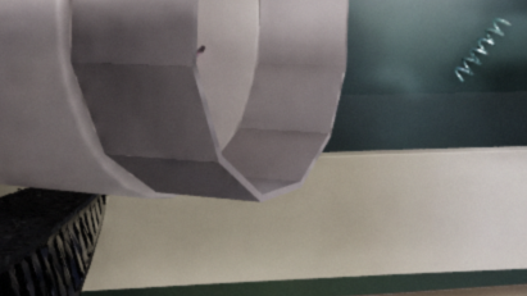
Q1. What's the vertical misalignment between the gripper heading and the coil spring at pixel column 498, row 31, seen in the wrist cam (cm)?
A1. Down by 0.4 centimetres.

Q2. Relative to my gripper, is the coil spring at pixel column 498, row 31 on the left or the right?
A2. Right.

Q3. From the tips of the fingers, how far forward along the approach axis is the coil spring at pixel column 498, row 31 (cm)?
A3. 7.1 centimetres.

